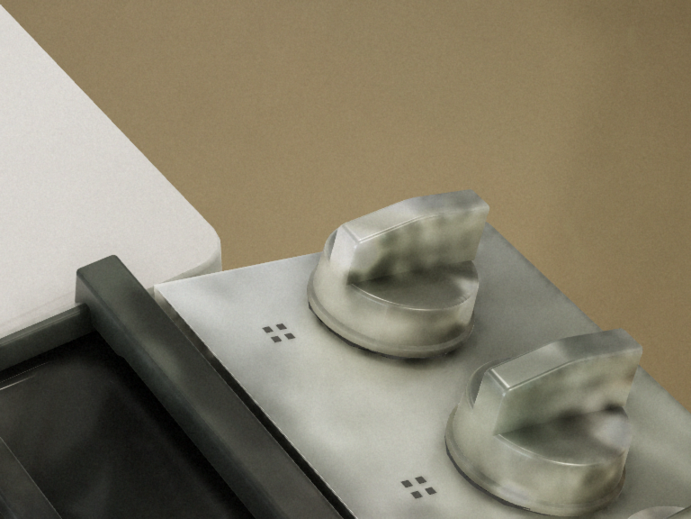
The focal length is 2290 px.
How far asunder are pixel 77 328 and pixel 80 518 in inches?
2.25

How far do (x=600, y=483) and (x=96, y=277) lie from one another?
16.1cm

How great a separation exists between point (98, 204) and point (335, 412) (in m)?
0.128

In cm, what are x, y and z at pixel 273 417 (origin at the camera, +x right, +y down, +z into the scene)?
(-2.1, 4.6, 66.6)

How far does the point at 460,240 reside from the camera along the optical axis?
716 millimetres

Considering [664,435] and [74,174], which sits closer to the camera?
[664,435]

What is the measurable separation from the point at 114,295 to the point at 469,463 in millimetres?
116

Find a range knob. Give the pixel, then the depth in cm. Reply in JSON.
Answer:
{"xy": [410, 275], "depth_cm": 70.9}

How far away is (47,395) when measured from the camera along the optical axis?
0.689 metres

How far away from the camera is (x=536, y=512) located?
65.5 centimetres

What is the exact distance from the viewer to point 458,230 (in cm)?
71.3

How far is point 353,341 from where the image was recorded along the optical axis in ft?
2.306

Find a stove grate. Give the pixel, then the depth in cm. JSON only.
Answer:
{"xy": [98, 292], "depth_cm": 68.0}

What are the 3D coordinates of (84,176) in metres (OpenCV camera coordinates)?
(-0.087, -0.028, 0.765)

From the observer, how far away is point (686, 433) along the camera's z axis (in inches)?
27.72

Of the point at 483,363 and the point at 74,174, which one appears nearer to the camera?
the point at 483,363

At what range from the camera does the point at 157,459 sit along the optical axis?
0.667m

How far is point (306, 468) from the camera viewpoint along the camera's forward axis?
2.148 ft

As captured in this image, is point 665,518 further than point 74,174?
No
